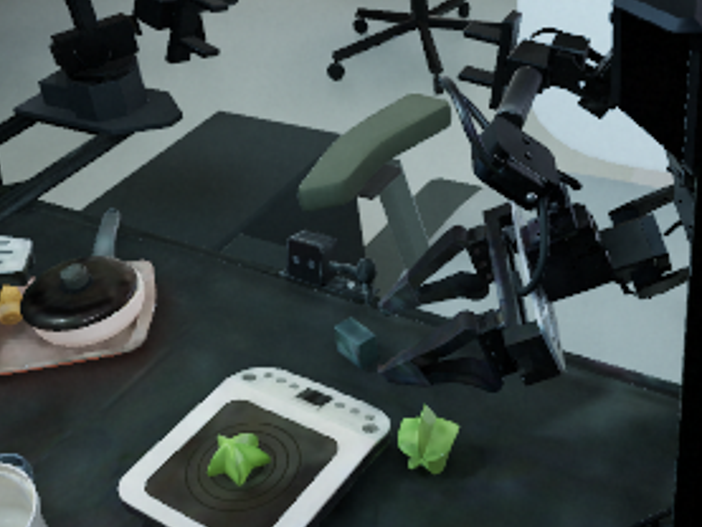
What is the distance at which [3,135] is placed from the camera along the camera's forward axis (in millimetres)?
1362

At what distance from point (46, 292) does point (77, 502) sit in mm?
239

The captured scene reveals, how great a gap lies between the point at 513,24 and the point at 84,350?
1.702 ft

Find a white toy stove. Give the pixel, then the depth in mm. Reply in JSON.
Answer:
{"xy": [340, 439], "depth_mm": 780}

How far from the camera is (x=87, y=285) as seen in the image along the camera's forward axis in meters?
0.96

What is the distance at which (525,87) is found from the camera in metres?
0.93

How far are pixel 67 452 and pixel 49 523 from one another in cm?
7.5

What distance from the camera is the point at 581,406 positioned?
0.82m

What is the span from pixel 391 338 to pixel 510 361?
30.5 centimetres

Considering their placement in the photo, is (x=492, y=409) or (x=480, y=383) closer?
(x=480, y=383)

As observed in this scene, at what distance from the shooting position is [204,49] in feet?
3.24

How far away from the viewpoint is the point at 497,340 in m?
0.61

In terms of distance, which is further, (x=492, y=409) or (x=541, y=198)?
(x=492, y=409)

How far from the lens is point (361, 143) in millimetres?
1386

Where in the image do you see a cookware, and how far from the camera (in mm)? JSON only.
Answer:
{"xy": [102, 295], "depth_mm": 951}

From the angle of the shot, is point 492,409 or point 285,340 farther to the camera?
point 285,340

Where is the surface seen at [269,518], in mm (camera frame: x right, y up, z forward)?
(-59, -181, 726)

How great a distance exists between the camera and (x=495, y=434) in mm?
811

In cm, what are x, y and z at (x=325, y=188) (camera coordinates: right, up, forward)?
(-3.4, 10.0, 131.0)
